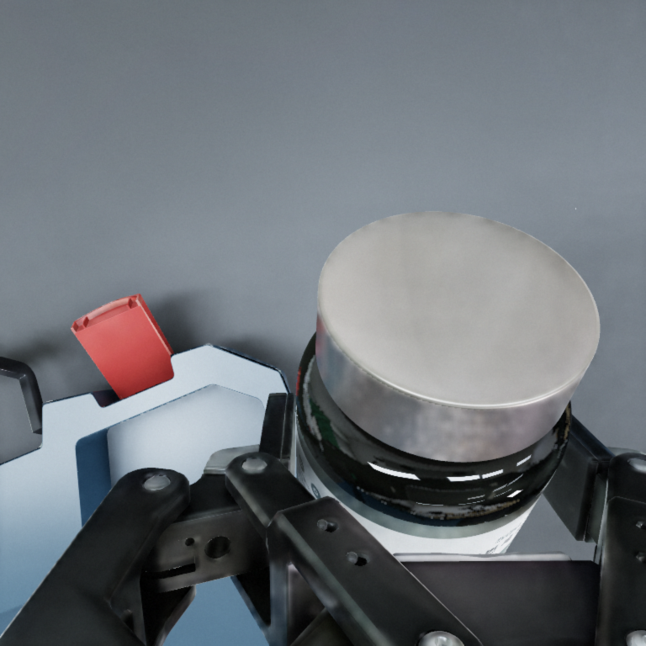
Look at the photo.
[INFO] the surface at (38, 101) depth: 344 mm
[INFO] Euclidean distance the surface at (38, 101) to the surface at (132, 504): 319 mm
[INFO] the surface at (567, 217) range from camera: 326 mm
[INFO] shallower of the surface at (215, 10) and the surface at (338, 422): The surface at (338, 422)
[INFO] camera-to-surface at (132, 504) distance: 104 mm
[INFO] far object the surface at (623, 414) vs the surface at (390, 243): The surface at (623, 414)
